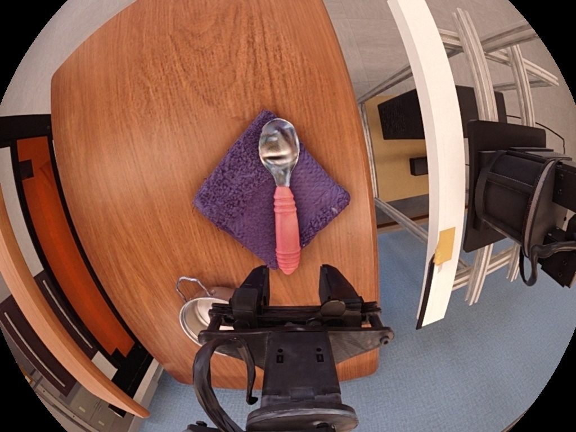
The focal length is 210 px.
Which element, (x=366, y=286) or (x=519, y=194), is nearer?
(x=519, y=194)

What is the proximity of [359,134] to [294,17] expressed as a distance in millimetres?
127

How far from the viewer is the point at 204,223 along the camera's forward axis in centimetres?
19.4

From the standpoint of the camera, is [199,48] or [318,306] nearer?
[318,306]

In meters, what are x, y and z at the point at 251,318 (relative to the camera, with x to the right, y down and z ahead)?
(-0.020, 0.055, 0.104)

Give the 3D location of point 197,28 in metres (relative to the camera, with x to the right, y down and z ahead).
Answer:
(-0.086, -0.179, 0.133)

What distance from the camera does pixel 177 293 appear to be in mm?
224

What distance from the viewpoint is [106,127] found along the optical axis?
0.161 meters

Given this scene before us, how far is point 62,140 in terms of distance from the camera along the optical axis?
0.525 feet

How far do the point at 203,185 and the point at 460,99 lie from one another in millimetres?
495

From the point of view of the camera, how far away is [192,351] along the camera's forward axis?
262 millimetres

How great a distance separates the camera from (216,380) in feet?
0.954

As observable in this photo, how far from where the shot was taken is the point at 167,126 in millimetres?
165

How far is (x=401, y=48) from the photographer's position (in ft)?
1.976

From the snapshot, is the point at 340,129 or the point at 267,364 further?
the point at 340,129

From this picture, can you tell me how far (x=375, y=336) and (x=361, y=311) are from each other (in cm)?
1.9

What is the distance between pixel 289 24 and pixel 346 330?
0.756 feet

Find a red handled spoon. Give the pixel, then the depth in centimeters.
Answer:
(277,157), 15.8 centimeters
